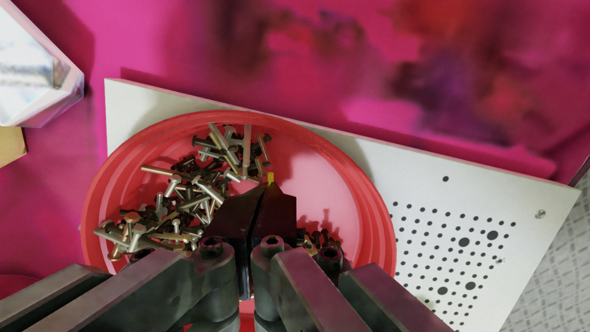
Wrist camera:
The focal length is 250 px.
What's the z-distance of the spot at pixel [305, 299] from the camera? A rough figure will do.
About 0.04 m.

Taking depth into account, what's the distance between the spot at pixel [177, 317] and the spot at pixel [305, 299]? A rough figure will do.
About 0.03 m.

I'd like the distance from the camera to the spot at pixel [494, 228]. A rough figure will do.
About 0.13 m.

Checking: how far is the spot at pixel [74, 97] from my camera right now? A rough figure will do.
About 0.12 m.

